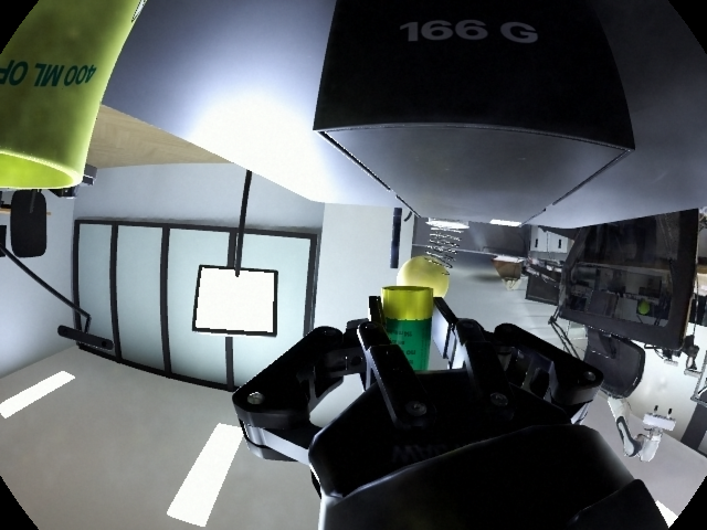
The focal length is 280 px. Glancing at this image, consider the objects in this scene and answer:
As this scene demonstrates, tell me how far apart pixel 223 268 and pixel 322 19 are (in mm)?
793

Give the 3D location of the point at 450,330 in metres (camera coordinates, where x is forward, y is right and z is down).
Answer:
(0.132, 0.048, 0.033)

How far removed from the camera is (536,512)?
0.02 meters

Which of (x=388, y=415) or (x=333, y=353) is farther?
(x=333, y=353)

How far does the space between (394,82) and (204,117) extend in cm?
22.7

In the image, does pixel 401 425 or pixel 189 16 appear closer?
pixel 401 425

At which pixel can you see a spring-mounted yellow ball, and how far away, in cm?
[420,268], 35.9 cm

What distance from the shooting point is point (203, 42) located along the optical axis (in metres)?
0.11

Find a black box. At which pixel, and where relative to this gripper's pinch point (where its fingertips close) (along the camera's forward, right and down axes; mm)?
(473,186), offset (-44, 28, -67)

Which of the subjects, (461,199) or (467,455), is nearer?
(467,455)

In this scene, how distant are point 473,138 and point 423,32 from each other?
40 millimetres

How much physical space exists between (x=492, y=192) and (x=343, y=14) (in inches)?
4.32

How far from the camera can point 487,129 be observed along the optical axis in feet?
0.22

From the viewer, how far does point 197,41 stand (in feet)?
0.36

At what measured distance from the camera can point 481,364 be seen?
0.09 m

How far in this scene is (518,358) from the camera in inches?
4.45

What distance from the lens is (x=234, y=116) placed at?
221 mm

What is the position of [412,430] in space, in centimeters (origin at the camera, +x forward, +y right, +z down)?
(6.4, 1.5, 4.3)

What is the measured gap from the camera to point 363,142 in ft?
0.30
